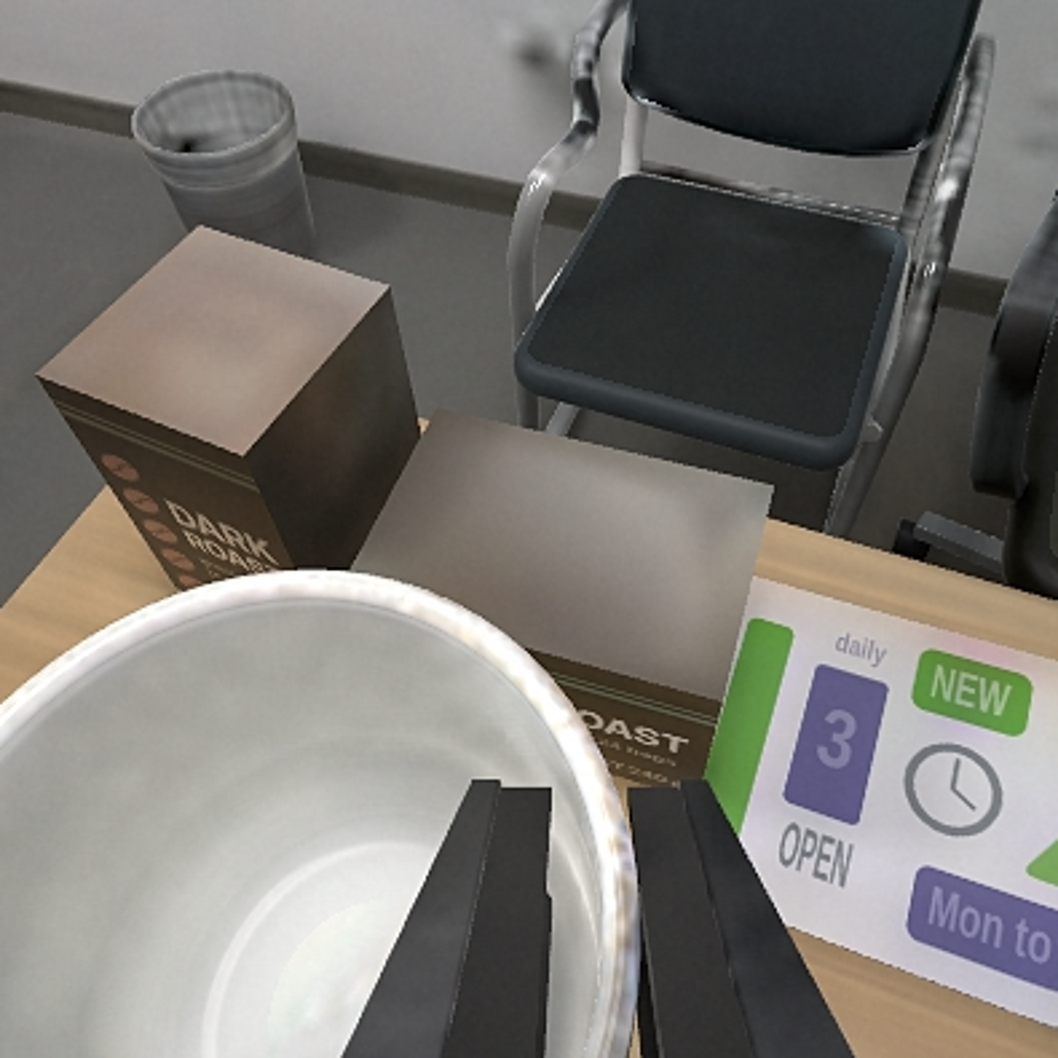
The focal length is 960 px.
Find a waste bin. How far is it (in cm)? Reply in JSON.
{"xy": [234, 164], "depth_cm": 157.7}
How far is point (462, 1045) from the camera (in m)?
0.083
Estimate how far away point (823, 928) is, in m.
0.378
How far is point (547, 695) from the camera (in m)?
0.126
